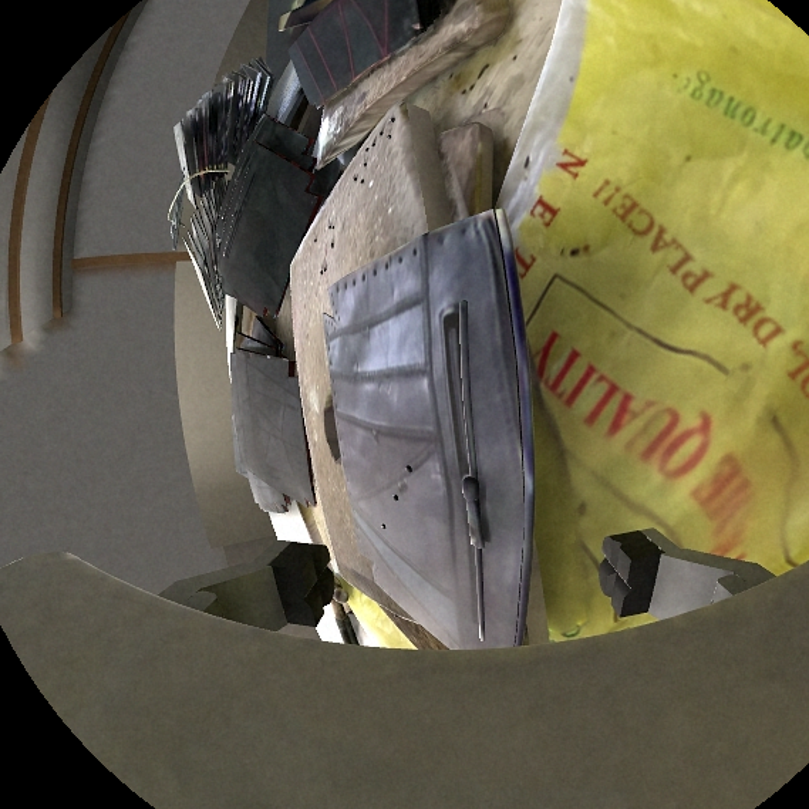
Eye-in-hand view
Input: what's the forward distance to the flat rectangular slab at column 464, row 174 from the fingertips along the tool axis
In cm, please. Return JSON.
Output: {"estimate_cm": 9.0}
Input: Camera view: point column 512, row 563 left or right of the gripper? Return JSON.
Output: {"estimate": "right"}
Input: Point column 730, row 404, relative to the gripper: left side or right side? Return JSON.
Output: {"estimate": "right"}
